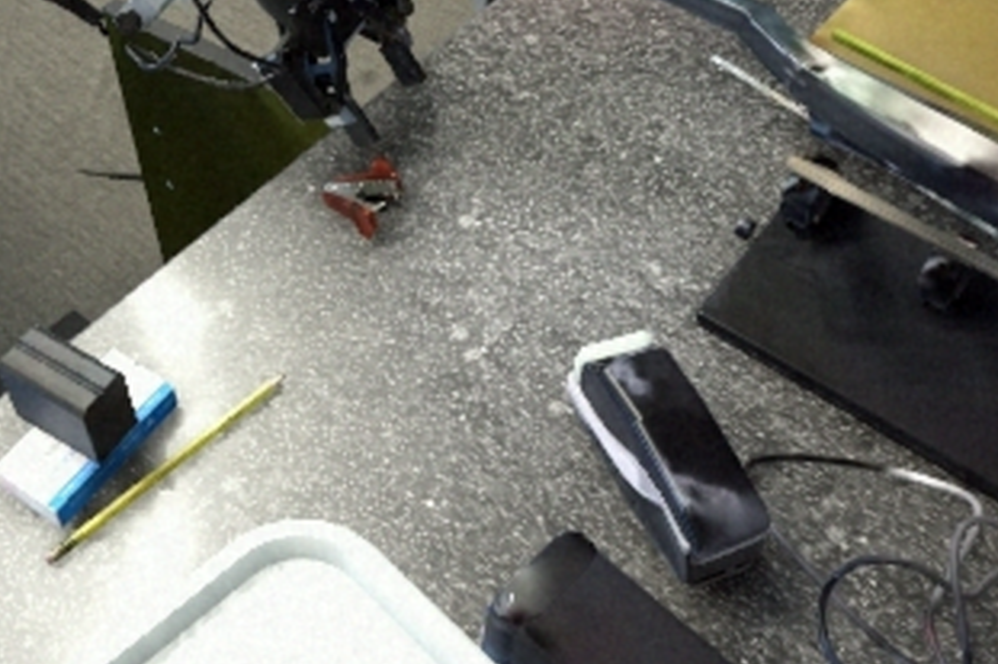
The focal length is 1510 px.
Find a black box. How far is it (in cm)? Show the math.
Pixel: (78, 415)
Edge pixels: (3, 354), (131, 431)
Span in the image = √((131 − 3)² + (431 − 354)²) = 149 px
Actual span ≈ 9.3 cm
Depth = focal length × actual span / span in the image = 1510 × 9.3 / 149 = 94.2 cm
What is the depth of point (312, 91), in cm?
104.5
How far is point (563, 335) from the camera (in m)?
1.003
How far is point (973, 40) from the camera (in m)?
1.081
